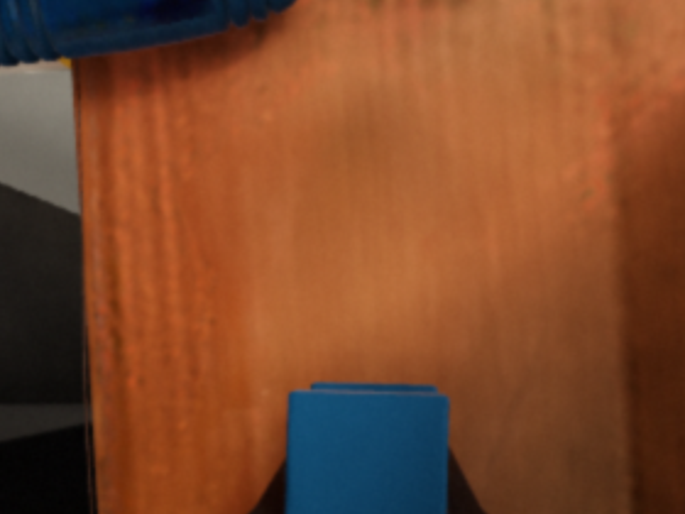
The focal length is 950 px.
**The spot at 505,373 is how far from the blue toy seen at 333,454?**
Approximately 2.8 in

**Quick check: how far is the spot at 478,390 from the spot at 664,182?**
Approximately 2.7 in

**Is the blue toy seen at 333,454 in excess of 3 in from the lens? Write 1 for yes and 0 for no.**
1

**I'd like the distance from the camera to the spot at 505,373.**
Approximately 9.1 in

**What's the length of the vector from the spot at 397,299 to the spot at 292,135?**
Approximately 1.9 in

